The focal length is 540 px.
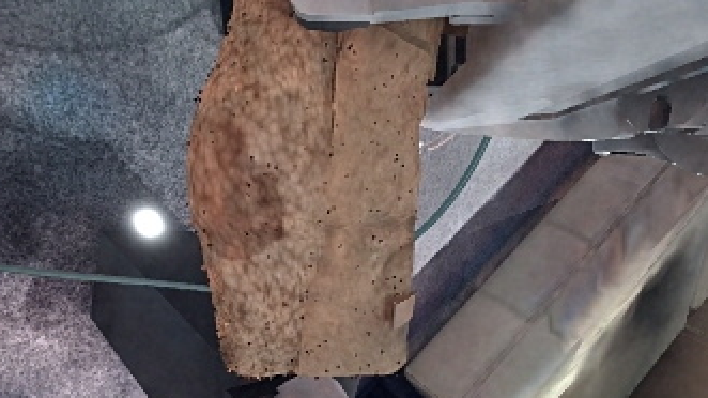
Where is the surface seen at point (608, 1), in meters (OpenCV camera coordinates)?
(0.040, -0.031, 0.091)

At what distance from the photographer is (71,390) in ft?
2.657

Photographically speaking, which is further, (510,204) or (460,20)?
(510,204)

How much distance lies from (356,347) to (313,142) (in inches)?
2.24

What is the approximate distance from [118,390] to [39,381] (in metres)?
0.130

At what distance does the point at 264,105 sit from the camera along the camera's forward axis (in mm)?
130

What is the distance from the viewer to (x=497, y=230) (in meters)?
1.525

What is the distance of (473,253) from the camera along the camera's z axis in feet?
4.873

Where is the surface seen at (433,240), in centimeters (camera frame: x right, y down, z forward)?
(19.2, 10.6, 133.1)

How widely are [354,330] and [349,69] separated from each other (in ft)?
0.223

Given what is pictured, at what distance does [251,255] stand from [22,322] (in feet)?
2.485

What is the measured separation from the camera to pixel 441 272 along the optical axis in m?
1.411

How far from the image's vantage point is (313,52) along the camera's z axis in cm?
13.5

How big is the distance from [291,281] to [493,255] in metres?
1.492

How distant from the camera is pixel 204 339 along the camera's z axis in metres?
0.560

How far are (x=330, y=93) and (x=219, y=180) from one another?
0.118 ft

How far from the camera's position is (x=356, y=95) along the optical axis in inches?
5.39

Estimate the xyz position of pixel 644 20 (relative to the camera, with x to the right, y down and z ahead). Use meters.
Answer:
(0.051, -0.031, 0.101)

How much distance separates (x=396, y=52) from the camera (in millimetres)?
142
